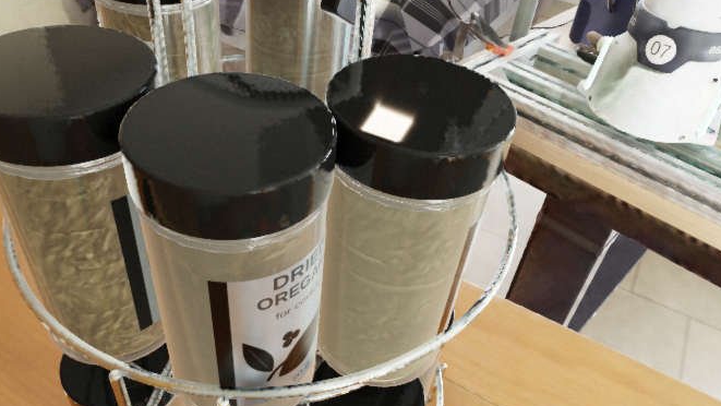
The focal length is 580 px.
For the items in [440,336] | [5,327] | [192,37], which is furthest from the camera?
[5,327]

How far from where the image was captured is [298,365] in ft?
0.511

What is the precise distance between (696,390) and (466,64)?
2.064ft

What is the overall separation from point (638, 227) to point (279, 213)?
2.554 feet

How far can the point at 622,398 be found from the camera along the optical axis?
355 millimetres

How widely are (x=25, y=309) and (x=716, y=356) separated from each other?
5.372 ft

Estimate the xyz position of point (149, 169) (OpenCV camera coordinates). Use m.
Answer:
(-0.039, -0.006, 0.107)

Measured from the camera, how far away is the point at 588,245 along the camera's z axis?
34.01 inches

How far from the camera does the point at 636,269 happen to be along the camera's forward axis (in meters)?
1.727

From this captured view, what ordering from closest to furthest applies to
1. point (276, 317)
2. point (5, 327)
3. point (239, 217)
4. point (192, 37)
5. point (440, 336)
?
point (239, 217), point (276, 317), point (440, 336), point (192, 37), point (5, 327)

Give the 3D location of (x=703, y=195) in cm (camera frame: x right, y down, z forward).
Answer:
(41.1, -0.9, 71.0)

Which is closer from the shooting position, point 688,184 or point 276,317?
point 276,317

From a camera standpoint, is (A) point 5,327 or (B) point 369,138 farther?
(A) point 5,327

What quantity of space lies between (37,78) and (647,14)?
72.9cm

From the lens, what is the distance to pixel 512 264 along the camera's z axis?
5.535 feet

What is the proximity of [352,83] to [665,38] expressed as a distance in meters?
0.672

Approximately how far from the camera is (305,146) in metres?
0.117

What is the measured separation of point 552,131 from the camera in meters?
0.815

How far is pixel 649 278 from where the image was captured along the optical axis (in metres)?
1.701

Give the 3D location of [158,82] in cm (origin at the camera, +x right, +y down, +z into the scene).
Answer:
(-4.8, -2.9, 13.7)

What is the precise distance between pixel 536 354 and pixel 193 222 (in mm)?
315

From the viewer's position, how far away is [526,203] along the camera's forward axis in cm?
191.3
